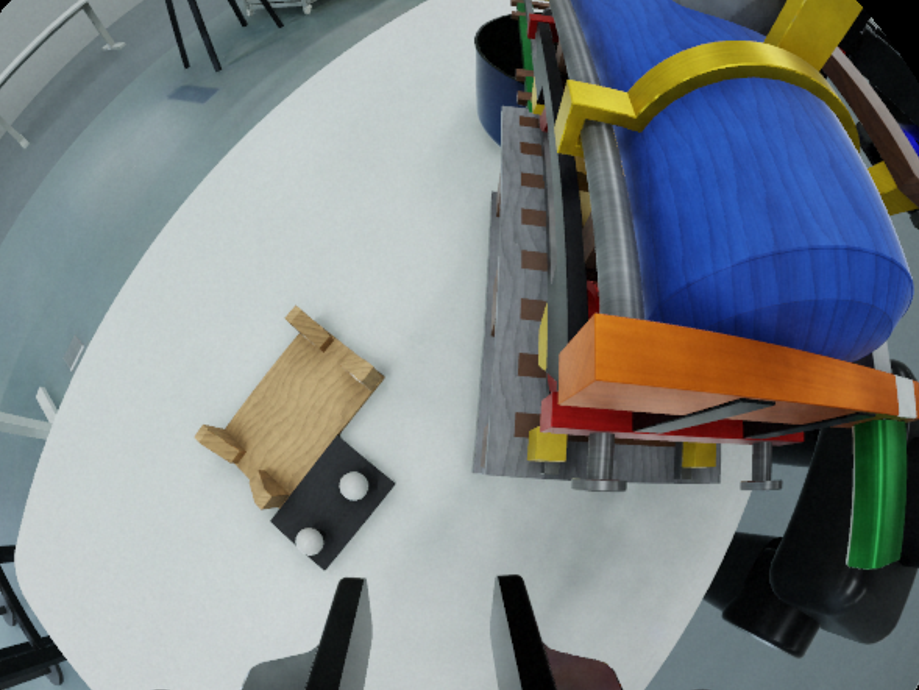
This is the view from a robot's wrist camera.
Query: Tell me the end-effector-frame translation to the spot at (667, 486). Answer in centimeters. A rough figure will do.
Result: Go 17 cm to the right, 5 cm down and 15 cm forward.
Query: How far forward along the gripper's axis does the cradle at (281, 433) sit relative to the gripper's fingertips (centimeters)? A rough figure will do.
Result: Something like 18 cm.
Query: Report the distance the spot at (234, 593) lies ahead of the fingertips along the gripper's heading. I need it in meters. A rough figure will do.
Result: Around 0.13 m forward.
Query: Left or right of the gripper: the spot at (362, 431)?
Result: Left, I think.
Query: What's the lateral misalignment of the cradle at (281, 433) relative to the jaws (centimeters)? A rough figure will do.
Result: I'd say 11 cm to the left.
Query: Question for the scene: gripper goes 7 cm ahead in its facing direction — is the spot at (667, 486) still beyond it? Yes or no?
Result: yes
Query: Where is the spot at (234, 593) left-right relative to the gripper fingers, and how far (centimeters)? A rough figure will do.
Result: My estimate is 15 cm to the left.
